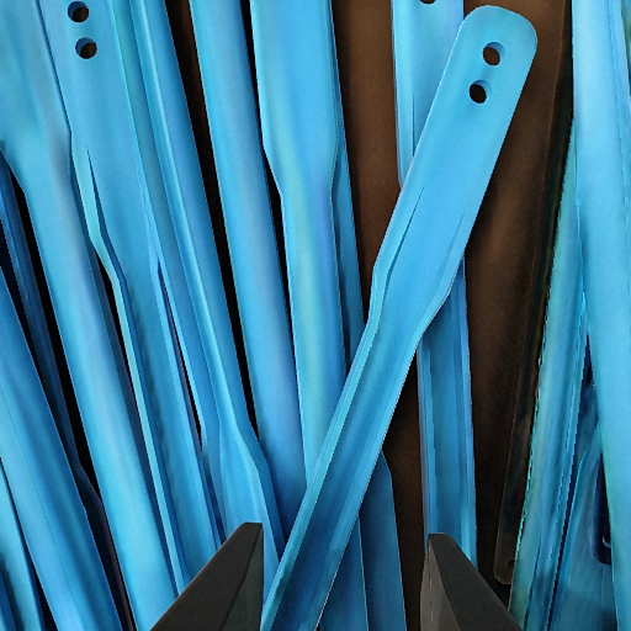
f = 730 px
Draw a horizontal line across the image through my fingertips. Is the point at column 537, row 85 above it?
Yes.
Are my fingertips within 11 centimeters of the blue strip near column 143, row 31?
yes
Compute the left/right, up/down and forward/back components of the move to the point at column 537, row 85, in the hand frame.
It needs 3.2 centimeters right, 5.9 centimeters up and 5.6 centimeters forward.
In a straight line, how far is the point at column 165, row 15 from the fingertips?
Looks like 9.0 centimeters.
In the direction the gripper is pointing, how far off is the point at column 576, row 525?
Roughly 1.1 centimeters ahead of the tips.
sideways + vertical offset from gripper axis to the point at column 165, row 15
Aligning the claw with the point at column 165, row 15 in the gripper's own frame takes 3.1 centimeters left and 7.1 centimeters up.
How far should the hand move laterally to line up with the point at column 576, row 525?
Around 3.6 centimeters right.
